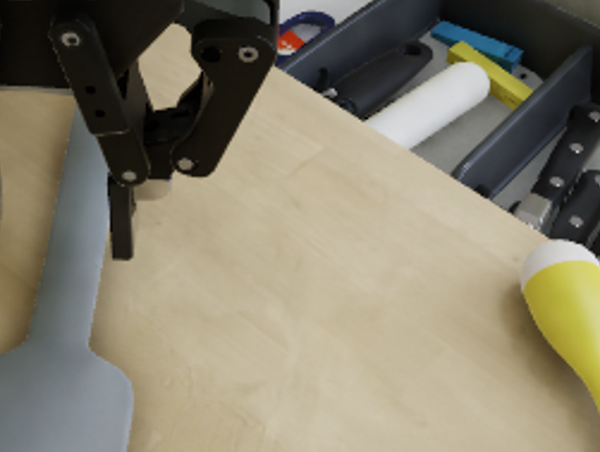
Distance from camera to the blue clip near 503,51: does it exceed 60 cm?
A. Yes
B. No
A.
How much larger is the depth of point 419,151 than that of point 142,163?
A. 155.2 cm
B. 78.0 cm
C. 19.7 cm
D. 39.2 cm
D.
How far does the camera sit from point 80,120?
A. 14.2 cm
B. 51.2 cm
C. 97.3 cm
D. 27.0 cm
B.
